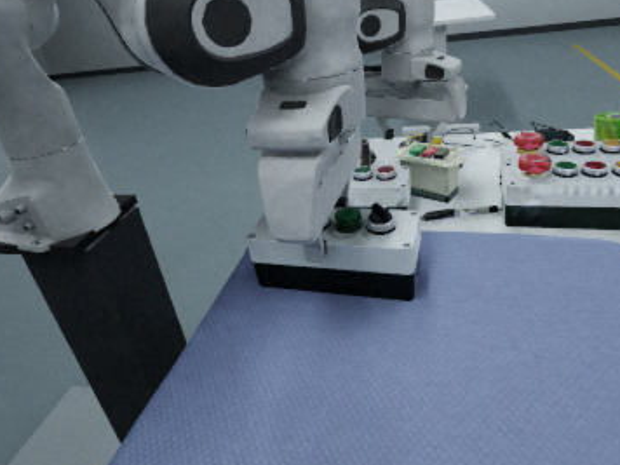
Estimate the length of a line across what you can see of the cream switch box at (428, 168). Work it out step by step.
Actual size ≈ 8.4 cm
Endpoints: (423, 198), (434, 144)
Apparent size = √((434 − 423)² + (198 − 144)²) = 55 px
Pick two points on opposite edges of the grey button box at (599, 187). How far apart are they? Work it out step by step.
Actual size ≈ 8.6 cm
Endpoints: (598, 229), (600, 162)
Apparent size = √((600 − 598)² + (229 − 162)²) = 67 px
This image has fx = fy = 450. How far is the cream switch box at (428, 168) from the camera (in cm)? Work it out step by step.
Distance = focal length × actual size ÷ apparent size = 450 × 8.4 ÷ 55 = 68.7 cm
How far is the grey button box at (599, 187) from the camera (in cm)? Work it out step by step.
Distance = focal length × actual size ÷ apparent size = 450 × 8.6 ÷ 67 = 57.8 cm
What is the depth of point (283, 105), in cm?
34.7
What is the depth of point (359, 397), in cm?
34.9
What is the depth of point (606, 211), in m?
0.56
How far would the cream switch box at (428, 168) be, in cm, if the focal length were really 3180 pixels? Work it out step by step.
Distance = focal length × actual size ÷ apparent size = 3180 × 8.4 ÷ 55 = 485.7 cm
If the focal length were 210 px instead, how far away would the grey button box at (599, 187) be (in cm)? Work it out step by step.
Distance = focal length × actual size ÷ apparent size = 210 × 8.6 ÷ 67 = 27.0 cm
